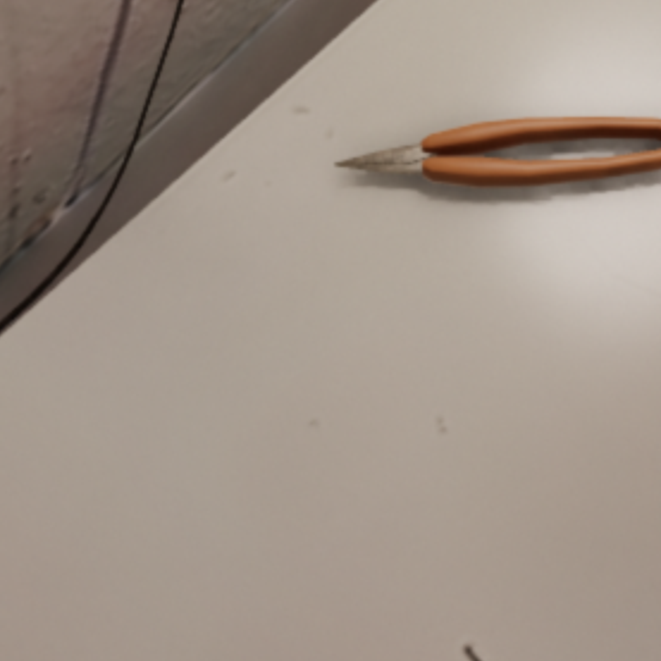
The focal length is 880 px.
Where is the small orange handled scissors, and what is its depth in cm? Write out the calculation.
Location: (433, 149)
Opposite edges: (512, 119), (518, 188)
Apparent size = √((518 - 512)² + (188 - 119)²) = 69 px
Actual size ≈ 2.0 cm
Distance from the camera = focal length · actual size / apparent size = 880 · 2.0 / 69 = 25.5 cm
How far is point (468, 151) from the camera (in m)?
0.264
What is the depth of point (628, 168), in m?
0.254
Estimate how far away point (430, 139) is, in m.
0.261
